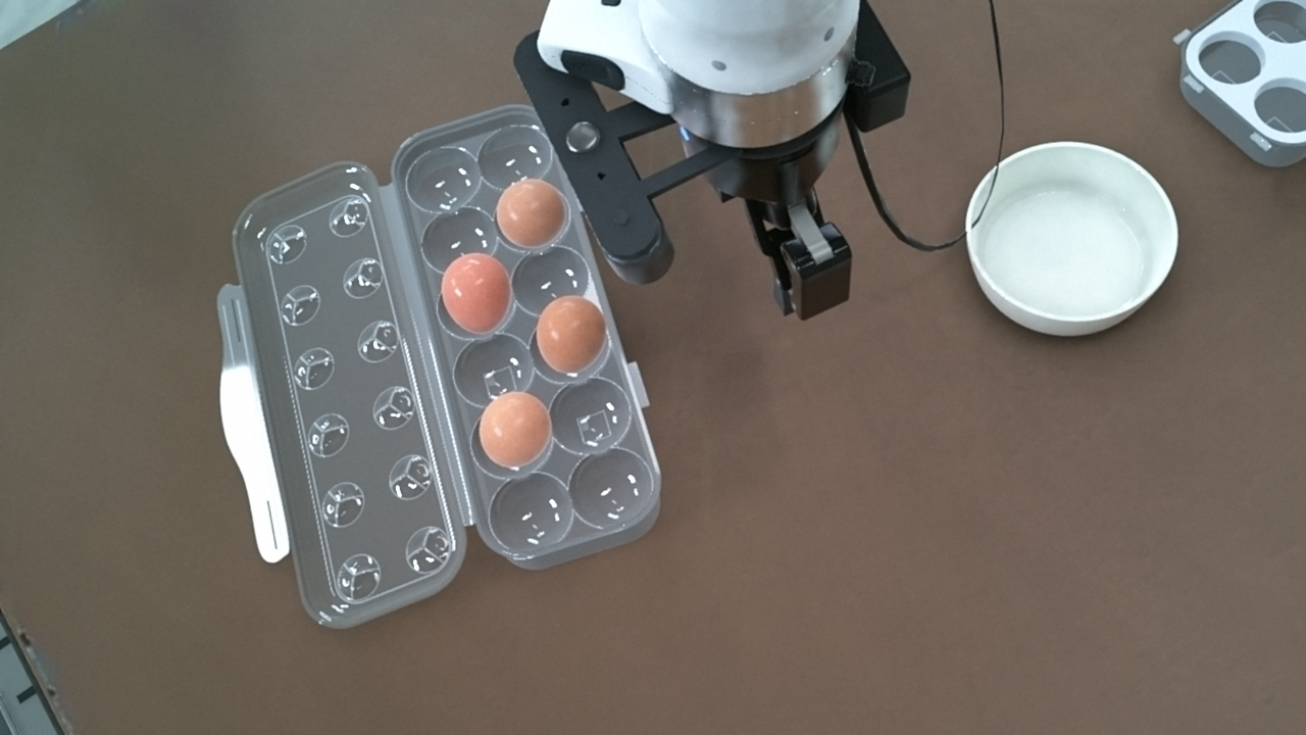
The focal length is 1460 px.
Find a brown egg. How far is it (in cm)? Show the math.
Location: (583, 336)
Opposite edges: (571, 296), (571, 373)
Size in pixels = 373 − 296 = 77 px
Real size ≈ 4.6 cm
Distance from the camera = focal length × real size / size in pixels = 1460 × 4.6 / 77 = 87.2 cm
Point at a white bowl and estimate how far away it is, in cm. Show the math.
Location: (1049, 256)
Opposite edges: (996, 307), (1139, 165)
Size in pixels = √((1139 − 996)² + (307 − 165)²) = 202 px
Real size ≈ 12.2 cm
Distance from the camera = focal length × real size / size in pixels = 1460 × 12.2 / 202 = 88.2 cm
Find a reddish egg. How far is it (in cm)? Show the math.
Location: (489, 295)
Opposite edges: (451, 265), (503, 318)
Size in pixels = √((503 − 451)² + (318 − 265)²) = 74 px
Real size ≈ 4.5 cm
Distance from the camera = focal length × real size / size in pixels = 1460 × 4.5 / 74 = 88.8 cm
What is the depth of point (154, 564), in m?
0.87
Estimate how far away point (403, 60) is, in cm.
100.0
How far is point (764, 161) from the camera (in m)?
0.64
